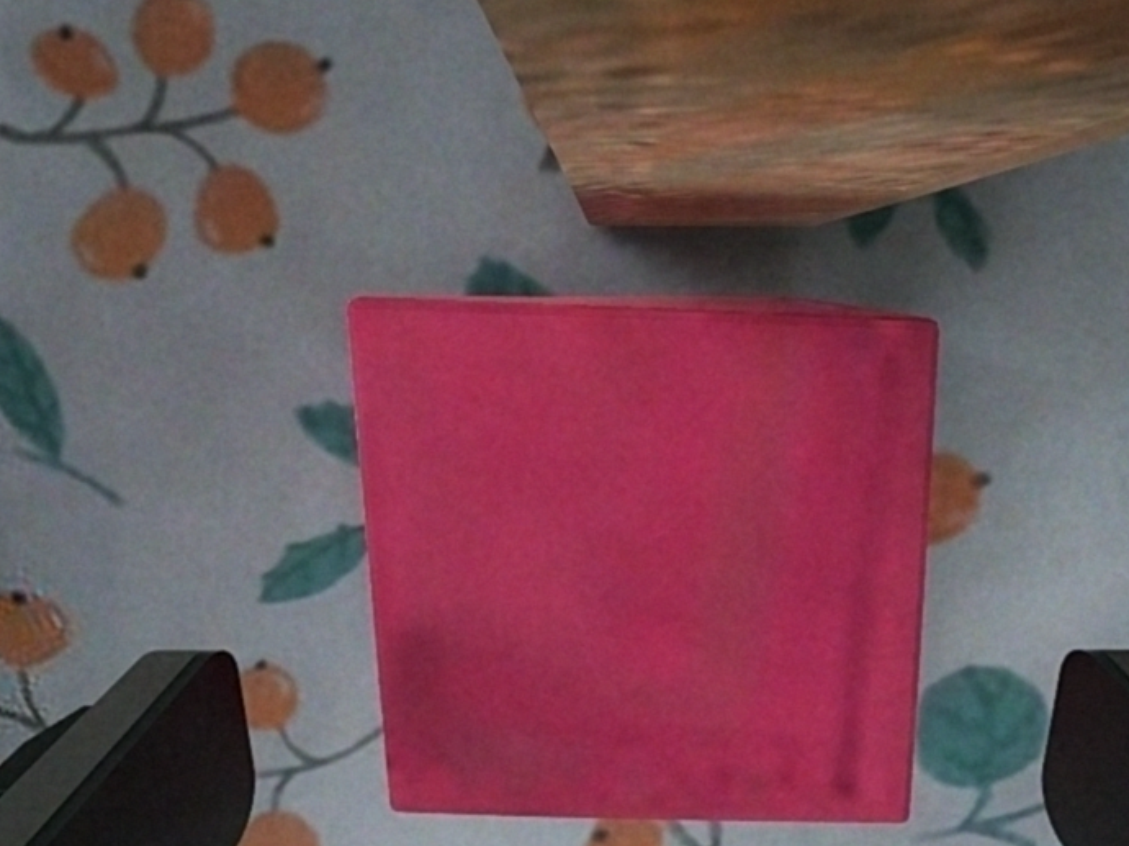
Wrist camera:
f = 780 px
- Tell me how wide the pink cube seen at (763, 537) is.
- 7.4 cm
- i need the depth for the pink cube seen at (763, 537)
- 10.2 cm
